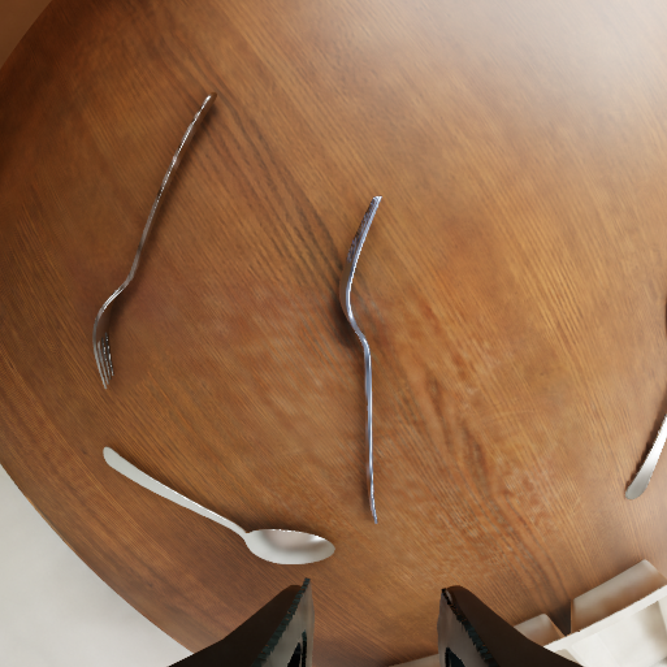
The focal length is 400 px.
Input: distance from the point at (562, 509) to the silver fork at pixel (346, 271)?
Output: approx. 21.5 cm
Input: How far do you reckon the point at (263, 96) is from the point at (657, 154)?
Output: approx. 21.7 cm
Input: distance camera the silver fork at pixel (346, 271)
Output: approx. 18.4 cm
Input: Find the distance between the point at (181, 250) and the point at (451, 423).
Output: approx. 18.3 cm
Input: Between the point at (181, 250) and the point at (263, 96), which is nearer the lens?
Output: the point at (263, 96)
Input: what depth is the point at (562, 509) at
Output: approx. 22.6 cm
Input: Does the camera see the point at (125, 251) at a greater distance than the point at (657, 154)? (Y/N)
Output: Y
